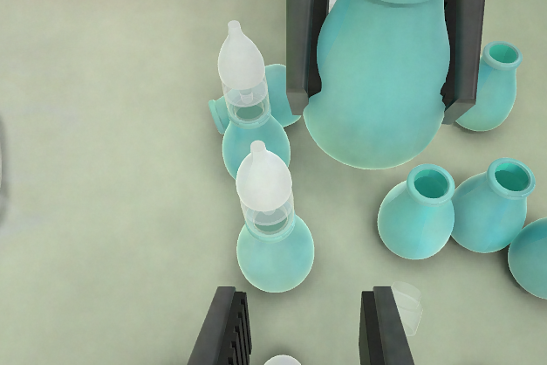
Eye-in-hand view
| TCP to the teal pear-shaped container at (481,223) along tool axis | 0.084 m |
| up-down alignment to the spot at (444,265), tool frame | down by 0.059 m |
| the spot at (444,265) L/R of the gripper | right |
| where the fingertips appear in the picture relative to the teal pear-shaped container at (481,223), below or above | below |
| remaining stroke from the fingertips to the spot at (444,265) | 0.091 m |
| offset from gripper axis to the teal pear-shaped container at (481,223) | right by 0.079 m and down by 0.028 m |
